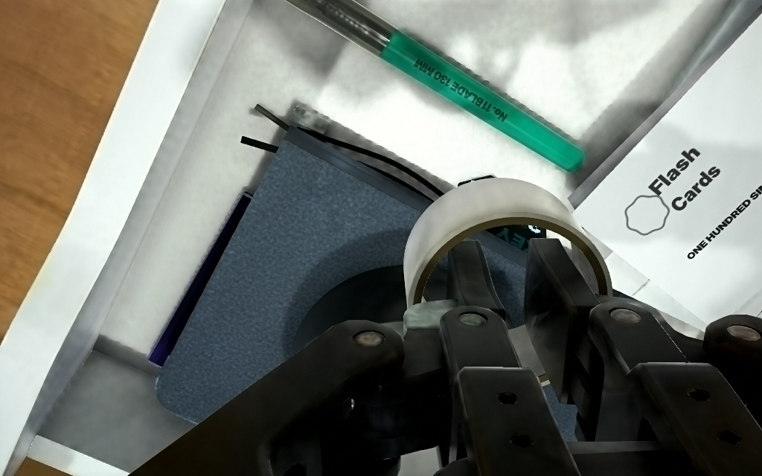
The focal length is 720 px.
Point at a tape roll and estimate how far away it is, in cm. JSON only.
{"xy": [440, 225], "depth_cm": 15.7}
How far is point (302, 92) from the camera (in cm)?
27.9
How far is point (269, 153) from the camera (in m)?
0.289
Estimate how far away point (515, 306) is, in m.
0.286
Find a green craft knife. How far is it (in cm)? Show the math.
Position in the image: (372, 40)
Edge pixels: (429, 88), (446, 61)
Size in pixels = sqrt((446 - 429)**2 + (88 - 61)**2) = 32 px
Physical size ~ 1.2 cm
Depth = focal length * physical size / size in pixels = 720 * 1.2 / 32 = 27.0 cm
